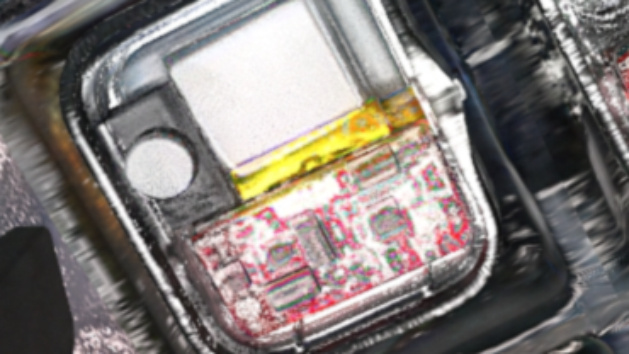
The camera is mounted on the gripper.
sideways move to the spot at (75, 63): 3 centimetres to the left
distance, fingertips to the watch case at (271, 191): 3 centimetres
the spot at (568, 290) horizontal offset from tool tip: 2 centimetres to the right
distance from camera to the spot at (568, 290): 13 centimetres
